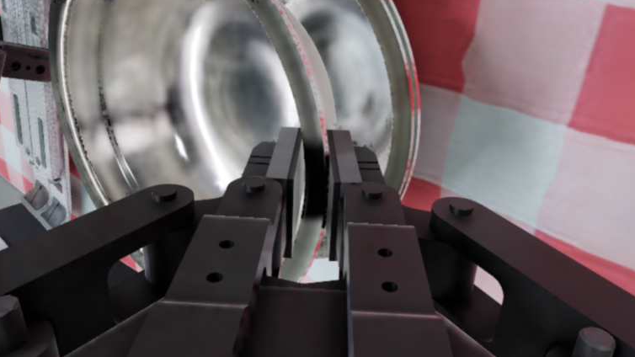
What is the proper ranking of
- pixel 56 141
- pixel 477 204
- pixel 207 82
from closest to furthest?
pixel 477 204 → pixel 207 82 → pixel 56 141

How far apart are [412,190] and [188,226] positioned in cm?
14.0

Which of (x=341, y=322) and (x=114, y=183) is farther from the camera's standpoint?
(x=114, y=183)

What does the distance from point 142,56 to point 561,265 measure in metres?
0.18

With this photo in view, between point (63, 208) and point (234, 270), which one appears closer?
point (234, 270)

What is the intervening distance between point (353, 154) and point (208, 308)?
0.08m

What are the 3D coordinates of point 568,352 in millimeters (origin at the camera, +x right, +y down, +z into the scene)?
(41, 28, 87)

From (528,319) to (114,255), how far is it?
7.5 centimetres

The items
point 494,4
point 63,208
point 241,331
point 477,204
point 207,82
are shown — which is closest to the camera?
point 241,331

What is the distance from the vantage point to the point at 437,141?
21.8 centimetres

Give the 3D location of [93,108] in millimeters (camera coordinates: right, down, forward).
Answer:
(-89, -28, 216)

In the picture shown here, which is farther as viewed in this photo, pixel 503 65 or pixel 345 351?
pixel 503 65

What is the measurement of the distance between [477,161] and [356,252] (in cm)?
13.4

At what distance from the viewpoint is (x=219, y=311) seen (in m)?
0.07

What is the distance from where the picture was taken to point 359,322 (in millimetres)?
69

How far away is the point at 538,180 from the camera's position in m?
0.20

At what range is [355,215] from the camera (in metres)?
0.11

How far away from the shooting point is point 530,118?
19.0 cm

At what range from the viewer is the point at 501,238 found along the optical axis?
10.4 cm

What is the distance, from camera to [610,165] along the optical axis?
0.18 m

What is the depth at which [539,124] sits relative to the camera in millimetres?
188

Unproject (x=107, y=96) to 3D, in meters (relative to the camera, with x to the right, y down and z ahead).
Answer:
(-0.084, -0.033, 0.217)

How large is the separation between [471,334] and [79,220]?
8.0cm
